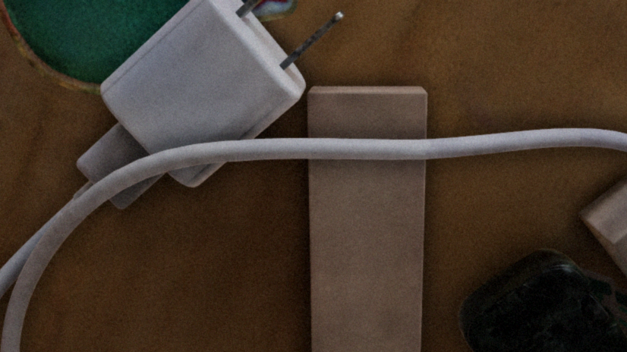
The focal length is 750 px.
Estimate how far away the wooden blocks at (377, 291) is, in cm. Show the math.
Real span ~ 2.4 cm
Edge pixels: (310, 291), (422, 291)
Span in pixels = 422 - 310 = 112 px
Distance = focal length * real span / span in pixels = 750 * 2.4 / 112 = 16.1 cm
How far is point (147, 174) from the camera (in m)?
0.14
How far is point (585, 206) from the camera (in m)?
0.17
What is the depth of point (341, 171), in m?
0.15
